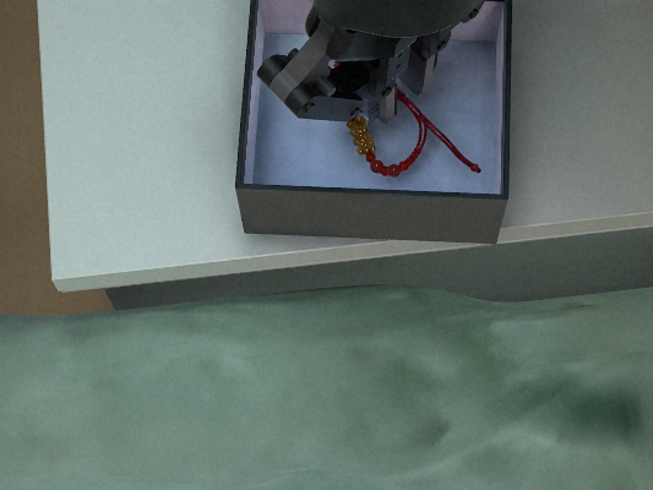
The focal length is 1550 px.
The distance between the lens and the spot at pixel (x=316, y=202) is 66.9 cm.
The distance between the lens and the red cord bracelet at (x=360, y=129) is 71.6 cm.
The distance between the lens and the spot at pixel (x=202, y=32) is 75.0 cm.
The distance between the lens and the spot at pixel (x=140, y=79) is 74.2 cm.
